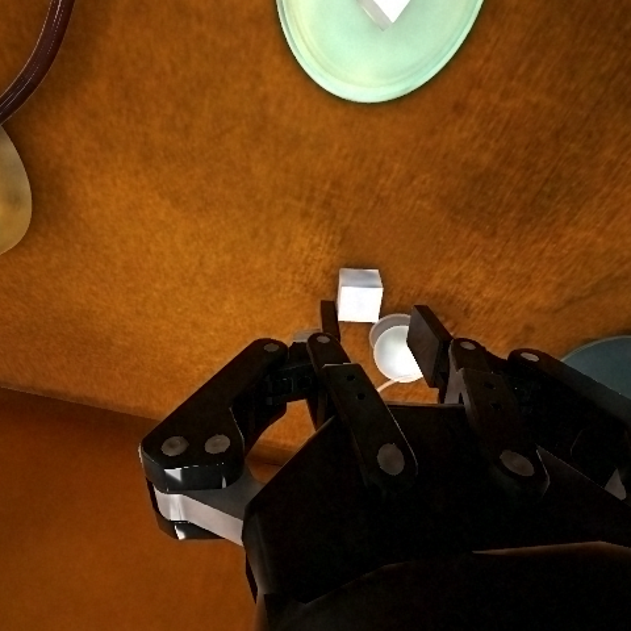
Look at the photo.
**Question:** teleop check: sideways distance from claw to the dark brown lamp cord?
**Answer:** Left: 136 millimetres.

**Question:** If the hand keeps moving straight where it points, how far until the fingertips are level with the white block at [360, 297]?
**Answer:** 35 millimetres.

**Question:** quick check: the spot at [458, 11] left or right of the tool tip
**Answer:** Right.

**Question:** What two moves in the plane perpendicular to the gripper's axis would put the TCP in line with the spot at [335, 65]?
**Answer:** Left: 21 millimetres, then up: 109 millimetres.

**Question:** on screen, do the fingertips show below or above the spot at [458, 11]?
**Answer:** The fingertips appear below the spot at [458, 11] in the picture.

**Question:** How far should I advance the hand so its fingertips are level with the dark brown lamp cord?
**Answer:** 20 millimetres.

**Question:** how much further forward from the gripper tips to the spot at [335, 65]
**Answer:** 31 millimetres.

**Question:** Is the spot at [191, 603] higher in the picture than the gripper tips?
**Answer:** No.

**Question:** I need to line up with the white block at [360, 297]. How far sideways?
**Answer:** Left: 1 millimetre.

